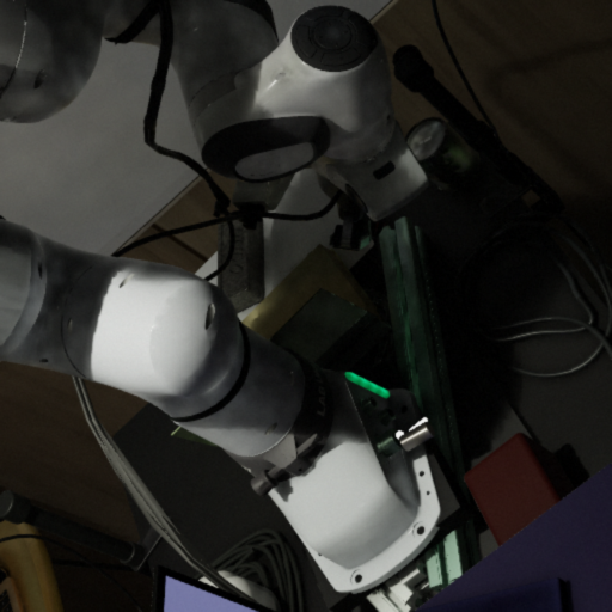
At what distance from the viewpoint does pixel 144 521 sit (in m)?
1.58

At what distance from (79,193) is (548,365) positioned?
83.2 cm

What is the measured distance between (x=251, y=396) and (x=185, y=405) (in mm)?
79

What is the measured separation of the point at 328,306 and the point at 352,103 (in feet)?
0.87

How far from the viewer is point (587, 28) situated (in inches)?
76.67

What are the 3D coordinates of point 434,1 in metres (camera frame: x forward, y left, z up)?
(1.159, -0.116, 0.275)

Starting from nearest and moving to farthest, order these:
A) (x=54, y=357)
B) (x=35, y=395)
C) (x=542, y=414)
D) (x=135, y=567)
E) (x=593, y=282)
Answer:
(x=54, y=357), (x=542, y=414), (x=135, y=567), (x=35, y=395), (x=593, y=282)

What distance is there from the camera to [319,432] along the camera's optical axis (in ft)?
3.93

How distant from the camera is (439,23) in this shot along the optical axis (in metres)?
1.18

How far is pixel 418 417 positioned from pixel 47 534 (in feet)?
4.20

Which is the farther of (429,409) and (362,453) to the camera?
(429,409)

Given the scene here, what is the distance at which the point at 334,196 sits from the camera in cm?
121.4

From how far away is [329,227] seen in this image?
59.18 inches

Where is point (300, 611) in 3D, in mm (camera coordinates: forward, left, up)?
(1351, 6, -322)

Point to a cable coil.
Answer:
[605, 282]

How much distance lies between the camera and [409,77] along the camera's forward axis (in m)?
1.25

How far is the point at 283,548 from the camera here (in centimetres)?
139.8

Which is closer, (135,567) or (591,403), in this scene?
(591,403)
